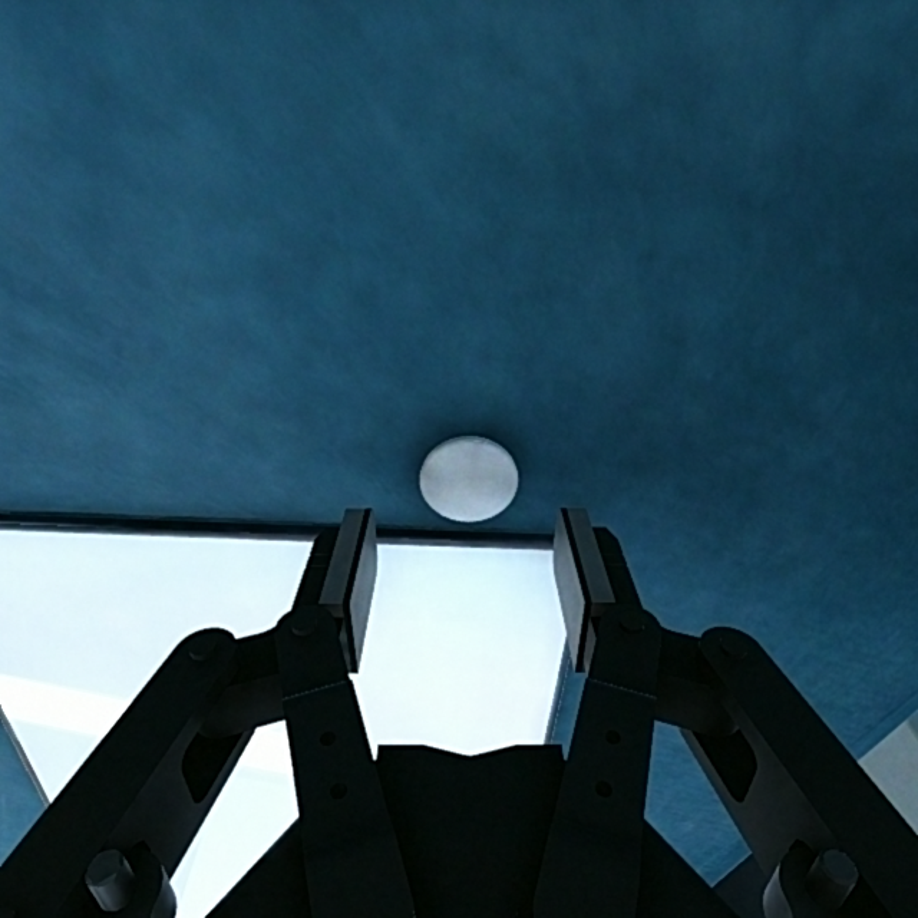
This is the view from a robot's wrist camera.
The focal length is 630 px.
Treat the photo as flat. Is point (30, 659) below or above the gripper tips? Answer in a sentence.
Point (30, 659) appears below the gripper tips in the photo.
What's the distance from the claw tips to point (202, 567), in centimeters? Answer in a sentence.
The separation between the fingertips and point (202, 567) measures 9.6 centimetres.
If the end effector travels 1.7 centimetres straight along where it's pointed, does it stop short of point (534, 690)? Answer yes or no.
yes
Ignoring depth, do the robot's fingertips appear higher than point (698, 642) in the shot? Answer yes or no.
Yes.
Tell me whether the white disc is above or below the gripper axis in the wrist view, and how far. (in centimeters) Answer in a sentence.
The up/down move of the end effector in its own frame that lines it up with the white disc is 0.3 centimetres up.
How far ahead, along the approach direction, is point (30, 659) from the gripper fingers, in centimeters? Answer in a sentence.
Along the gripper's pointing direction, point (30, 659) lies ahead of the fingertips by 2.8 centimetres.
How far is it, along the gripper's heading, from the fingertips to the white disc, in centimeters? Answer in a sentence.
Moving straight along its axis, the tool tip reaches the level of the white disc after 2.1 centimetres.
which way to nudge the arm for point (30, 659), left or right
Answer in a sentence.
To line up with point (30, 659), the gripper must shift left.
